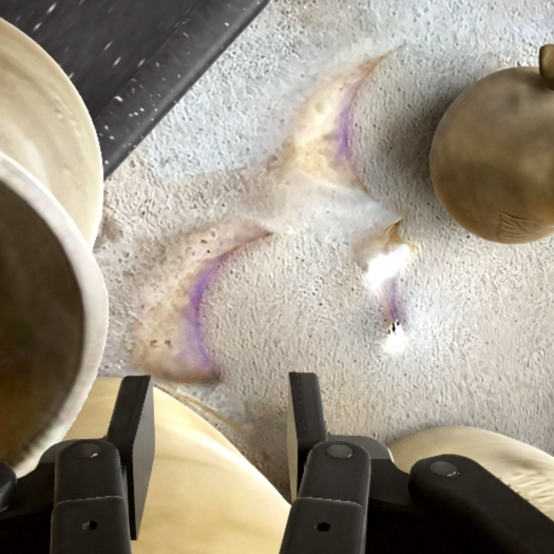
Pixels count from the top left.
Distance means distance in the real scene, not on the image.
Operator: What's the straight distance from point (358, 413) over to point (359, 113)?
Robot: 323 mm
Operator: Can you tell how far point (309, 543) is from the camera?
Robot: 124 mm
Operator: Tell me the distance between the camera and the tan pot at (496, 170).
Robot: 728 mm
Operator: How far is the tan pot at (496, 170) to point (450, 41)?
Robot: 157 mm
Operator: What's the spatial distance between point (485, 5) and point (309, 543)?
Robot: 770 mm
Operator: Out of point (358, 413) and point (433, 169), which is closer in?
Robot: Point (433, 169)
